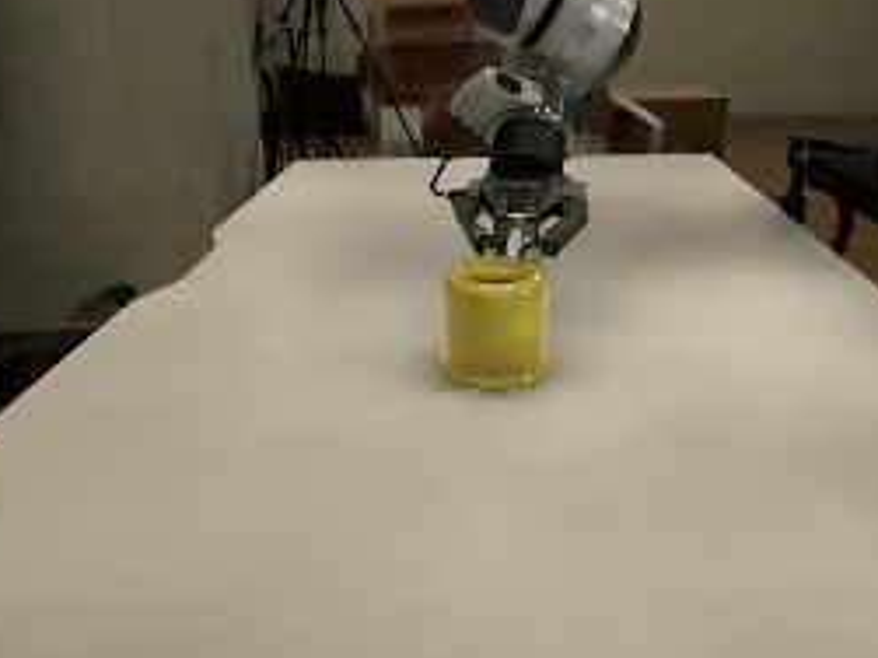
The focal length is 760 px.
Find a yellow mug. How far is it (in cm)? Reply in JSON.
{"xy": [498, 320], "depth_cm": 59.6}
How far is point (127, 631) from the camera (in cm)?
39.5
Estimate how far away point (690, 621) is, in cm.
39.1
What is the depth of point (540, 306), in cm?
61.1
